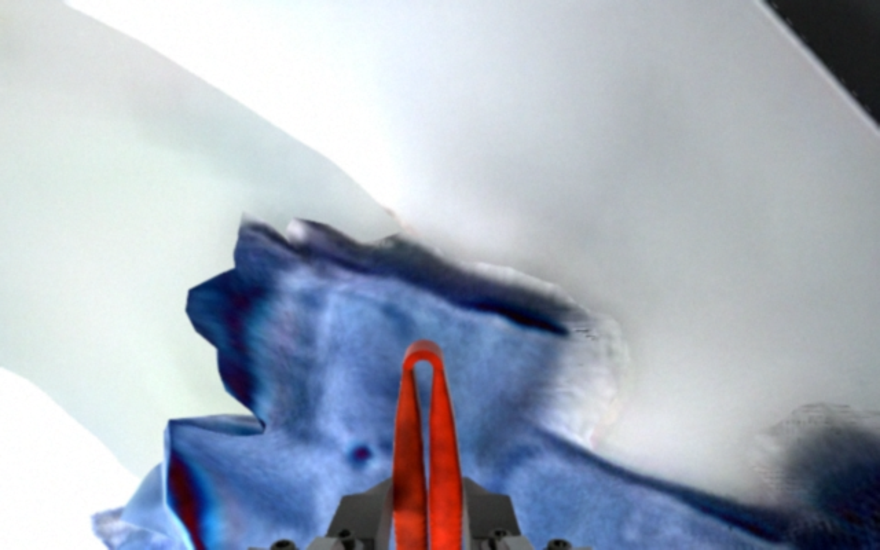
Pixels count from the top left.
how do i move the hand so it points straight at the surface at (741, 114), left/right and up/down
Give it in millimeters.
Aiming the tool tip at the surface at (741, 114) without moving forward requires 112 millimeters right and 129 millimeters up.
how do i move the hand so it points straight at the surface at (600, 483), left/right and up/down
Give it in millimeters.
Aiming the tool tip at the surface at (600, 483) without moving forward requires 74 millimeters right and 20 millimeters down.
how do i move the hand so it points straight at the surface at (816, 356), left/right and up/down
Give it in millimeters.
Aiming the tool tip at the surface at (816, 356) without moving forward requires 163 millimeters right and 36 millimeters up.
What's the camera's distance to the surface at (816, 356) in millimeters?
Looking through the camera, the surface at (816, 356) is about 232 millimeters away.
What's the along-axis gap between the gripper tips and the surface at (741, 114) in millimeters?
In the pointing direction, the distance still to close between the jaws and the surface at (741, 114) is 8 millimeters.
